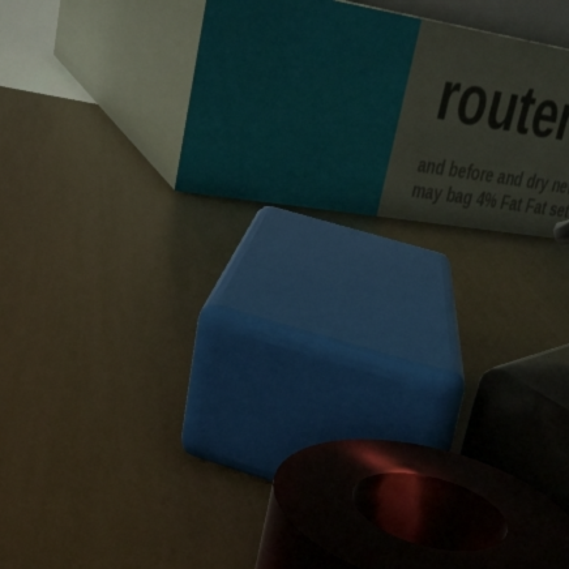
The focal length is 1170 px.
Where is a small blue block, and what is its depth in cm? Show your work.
Location: (369, 338)
Edges: (197, 327), (464, 388)
Apparent span = √((464 - 197)² + (388 - 327)²) = 274 px
Physical span ≈ 4.9 cm
Distance = focal length · physical span / apparent span = 1170 · 4.9 / 274 = 20.9 cm
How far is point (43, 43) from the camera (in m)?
0.641
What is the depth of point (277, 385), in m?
0.206
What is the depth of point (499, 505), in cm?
18.3
